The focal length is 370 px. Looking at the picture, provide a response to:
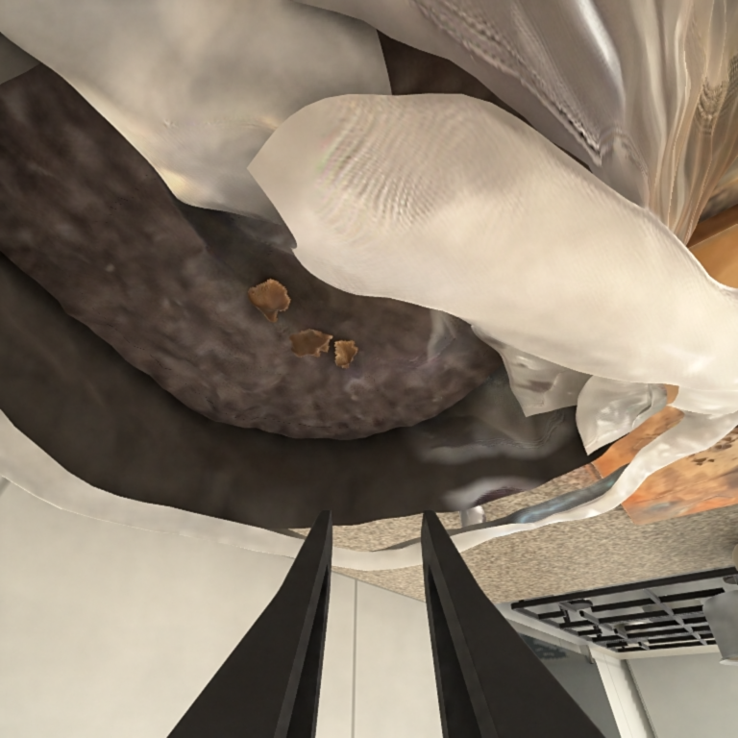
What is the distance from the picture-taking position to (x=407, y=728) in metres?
0.508

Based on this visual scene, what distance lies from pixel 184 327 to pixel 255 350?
30 mm

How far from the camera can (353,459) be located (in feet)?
0.683

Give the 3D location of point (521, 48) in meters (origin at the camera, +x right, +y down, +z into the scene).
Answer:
(0.021, -0.043, 0.050)

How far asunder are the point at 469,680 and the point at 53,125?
16.7 centimetres

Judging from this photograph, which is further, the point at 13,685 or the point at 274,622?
the point at 13,685

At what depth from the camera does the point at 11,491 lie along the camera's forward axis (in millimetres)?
305

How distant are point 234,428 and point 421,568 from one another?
423 mm

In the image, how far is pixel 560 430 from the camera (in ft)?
0.519

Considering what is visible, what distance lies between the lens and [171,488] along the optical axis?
0.148 m

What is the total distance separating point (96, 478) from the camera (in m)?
0.126

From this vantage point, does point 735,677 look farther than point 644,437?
Yes

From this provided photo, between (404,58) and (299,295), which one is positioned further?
(299,295)

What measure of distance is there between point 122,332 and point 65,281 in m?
0.029

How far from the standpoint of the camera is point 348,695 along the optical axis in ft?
1.511

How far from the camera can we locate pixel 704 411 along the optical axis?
0.082 metres

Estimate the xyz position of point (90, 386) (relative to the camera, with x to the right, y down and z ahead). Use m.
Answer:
(-0.105, 0.007, 0.140)
